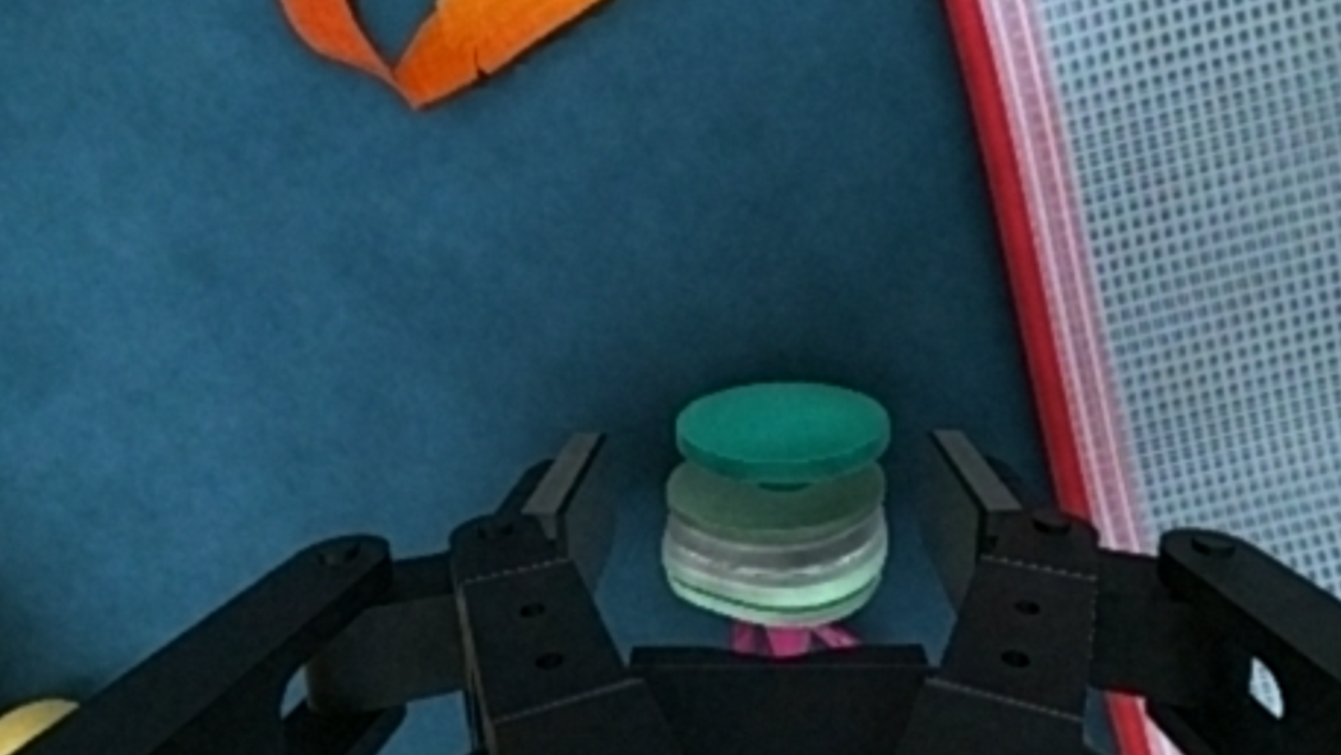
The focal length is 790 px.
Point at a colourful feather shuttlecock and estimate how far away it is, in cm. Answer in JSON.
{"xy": [739, 498], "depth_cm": 13.7}
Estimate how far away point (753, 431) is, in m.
0.13
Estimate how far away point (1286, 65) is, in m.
0.14
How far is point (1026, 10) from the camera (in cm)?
14.3
